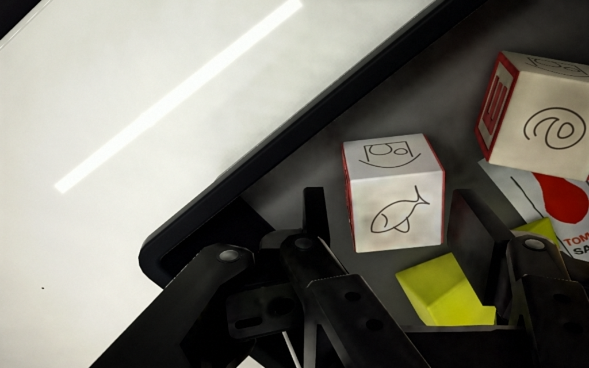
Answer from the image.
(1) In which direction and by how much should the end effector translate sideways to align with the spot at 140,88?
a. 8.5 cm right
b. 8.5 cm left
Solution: b. 8.5 cm left
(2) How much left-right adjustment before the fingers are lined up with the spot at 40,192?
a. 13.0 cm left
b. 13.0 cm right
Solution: a. 13.0 cm left
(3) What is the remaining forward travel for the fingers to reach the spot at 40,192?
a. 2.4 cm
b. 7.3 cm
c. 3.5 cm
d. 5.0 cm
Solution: a. 2.4 cm
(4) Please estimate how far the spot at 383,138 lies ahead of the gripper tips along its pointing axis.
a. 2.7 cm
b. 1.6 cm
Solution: b. 1.6 cm
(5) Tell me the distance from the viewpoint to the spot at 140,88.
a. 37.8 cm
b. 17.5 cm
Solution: b. 17.5 cm
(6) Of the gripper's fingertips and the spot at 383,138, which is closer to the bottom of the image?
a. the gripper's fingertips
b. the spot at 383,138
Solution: a. the gripper's fingertips
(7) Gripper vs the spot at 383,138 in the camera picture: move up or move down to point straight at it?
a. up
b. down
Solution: a. up
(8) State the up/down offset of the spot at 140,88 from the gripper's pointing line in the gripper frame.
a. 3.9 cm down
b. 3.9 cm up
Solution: b. 3.9 cm up
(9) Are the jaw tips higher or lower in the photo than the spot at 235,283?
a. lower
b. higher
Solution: b. higher
